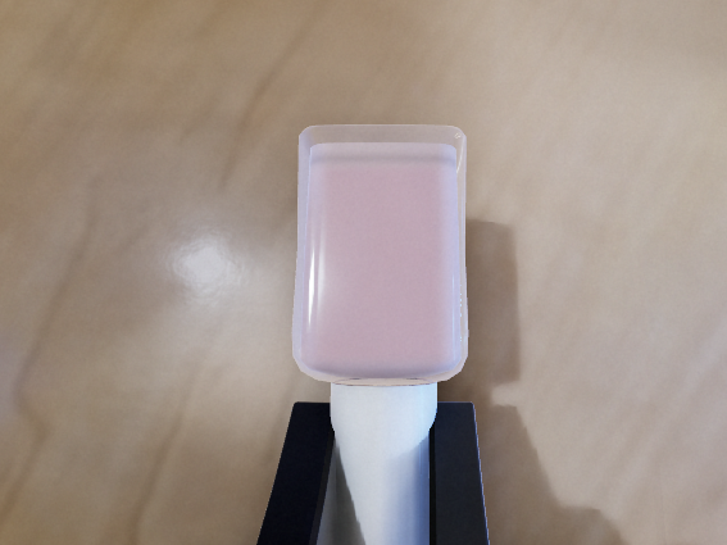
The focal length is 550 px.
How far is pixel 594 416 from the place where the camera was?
0.120m

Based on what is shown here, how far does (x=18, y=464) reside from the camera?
0.130m

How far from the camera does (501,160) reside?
0.128 metres

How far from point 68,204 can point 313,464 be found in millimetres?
93

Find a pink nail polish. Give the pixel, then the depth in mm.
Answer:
[360, 222], 83 mm

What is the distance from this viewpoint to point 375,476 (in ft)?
0.272

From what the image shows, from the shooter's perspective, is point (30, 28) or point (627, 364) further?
point (30, 28)

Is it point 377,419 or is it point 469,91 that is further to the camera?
point 469,91

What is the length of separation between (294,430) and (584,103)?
0.100 m

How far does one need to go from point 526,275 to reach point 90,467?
107 millimetres

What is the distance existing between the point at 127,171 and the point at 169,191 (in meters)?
0.011

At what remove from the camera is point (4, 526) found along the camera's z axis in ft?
0.422

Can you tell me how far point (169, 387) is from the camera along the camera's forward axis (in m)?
0.129

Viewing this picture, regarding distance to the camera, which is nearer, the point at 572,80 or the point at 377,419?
the point at 377,419

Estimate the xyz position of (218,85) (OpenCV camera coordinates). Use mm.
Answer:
(-35, -46, 136)

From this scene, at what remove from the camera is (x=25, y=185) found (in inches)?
5.40

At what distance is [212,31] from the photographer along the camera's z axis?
13.8 centimetres

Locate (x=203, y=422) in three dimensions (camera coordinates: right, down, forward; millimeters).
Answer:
(-35, 33, 127)
